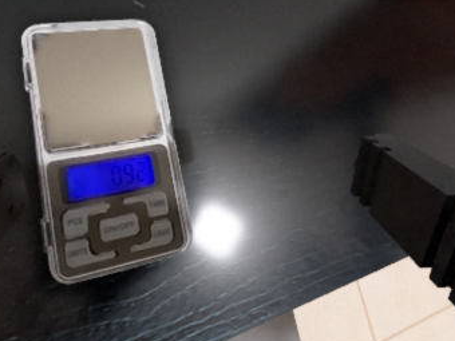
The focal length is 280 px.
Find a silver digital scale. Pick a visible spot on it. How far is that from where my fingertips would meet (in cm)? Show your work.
Where the fingertips would meet: pixel (193, 172), depth: about 7.0 cm
Silver digital scale: pixel (135, 206), depth: about 12.5 cm
Ahead = object depth - fingertip depth = 12.5 - 7.0 = 5.5 cm
Right of the fingertips: about -2.6 cm
Down from the fingertips: about 2.3 cm
Distance = sqrt(ahead^2 + right^2 + down^2) = sqrt(5.5^2 + (-2.6)^2 + 2.3^2) = 6.5 cm
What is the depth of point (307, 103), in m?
0.175
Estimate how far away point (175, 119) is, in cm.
15.3
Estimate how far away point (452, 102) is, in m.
0.206
